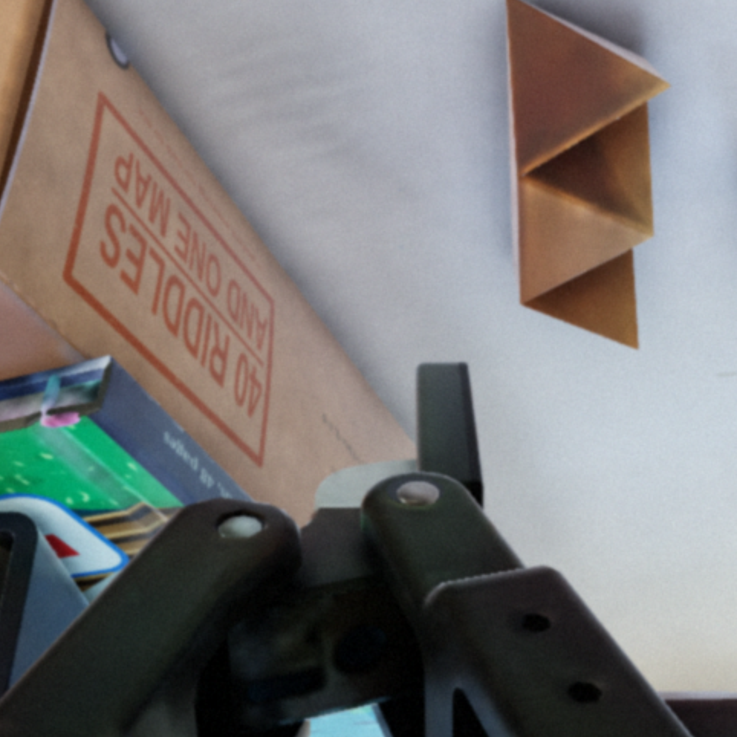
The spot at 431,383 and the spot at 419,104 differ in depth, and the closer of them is the spot at 431,383.
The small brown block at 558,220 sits 17.8 centimetres from the camera.
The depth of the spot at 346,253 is 21.8 centimetres.
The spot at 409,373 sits 25.2 centimetres from the camera.
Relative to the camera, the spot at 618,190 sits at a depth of 17.7 centimetres.
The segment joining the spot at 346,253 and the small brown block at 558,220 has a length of 5.2 centimetres.
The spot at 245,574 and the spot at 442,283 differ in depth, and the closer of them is the spot at 245,574.
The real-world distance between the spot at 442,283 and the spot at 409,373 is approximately 3.2 centimetres.
